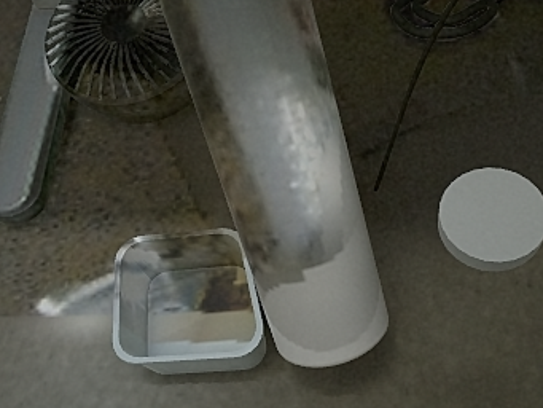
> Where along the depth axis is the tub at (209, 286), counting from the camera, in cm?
69.1
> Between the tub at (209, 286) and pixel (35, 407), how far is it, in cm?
21.1
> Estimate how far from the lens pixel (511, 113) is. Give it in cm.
73.9
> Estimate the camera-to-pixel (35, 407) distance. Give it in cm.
66.0
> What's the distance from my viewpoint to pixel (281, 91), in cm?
45.7
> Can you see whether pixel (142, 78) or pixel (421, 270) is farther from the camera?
pixel (142, 78)
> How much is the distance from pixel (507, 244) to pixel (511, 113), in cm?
47.3
